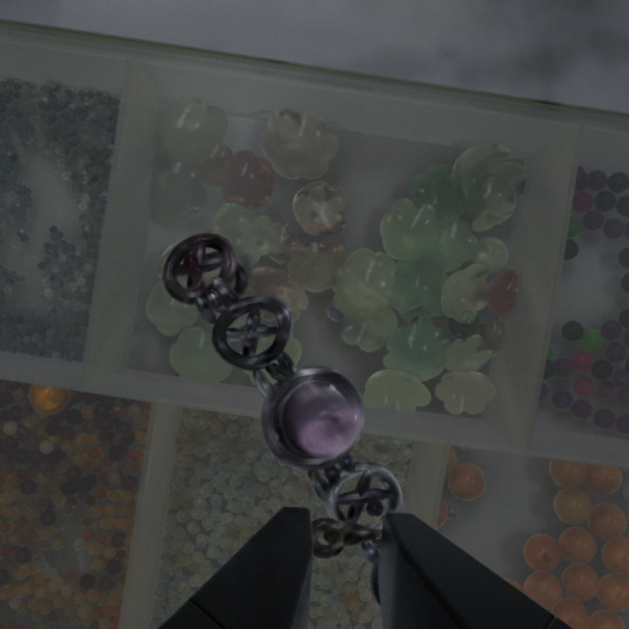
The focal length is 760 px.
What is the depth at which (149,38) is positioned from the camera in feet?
0.593

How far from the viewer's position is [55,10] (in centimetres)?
18.0

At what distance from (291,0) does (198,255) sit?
3.15 inches

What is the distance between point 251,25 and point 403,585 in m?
0.138

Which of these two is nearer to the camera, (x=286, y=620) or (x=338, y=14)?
(x=286, y=620)

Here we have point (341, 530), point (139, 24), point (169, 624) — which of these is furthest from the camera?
point (139, 24)

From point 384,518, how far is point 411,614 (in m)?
0.020

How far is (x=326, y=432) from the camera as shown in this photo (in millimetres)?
135

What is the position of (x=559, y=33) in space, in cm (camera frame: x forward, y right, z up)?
(18.1, 5.9, 6.7)

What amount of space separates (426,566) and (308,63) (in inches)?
5.13

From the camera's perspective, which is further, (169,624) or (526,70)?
(526,70)

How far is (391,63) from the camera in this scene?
0.594ft

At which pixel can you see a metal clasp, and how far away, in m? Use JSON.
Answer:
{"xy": [340, 530], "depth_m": 0.107}

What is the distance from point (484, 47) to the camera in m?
0.181

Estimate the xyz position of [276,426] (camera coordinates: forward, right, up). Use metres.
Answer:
(0.137, -0.007, -0.020)

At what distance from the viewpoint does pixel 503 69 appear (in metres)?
0.181

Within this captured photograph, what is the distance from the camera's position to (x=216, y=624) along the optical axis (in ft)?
0.229

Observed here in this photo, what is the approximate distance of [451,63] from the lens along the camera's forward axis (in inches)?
7.14

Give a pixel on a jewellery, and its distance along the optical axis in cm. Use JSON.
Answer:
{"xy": [311, 396], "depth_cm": 13.6}
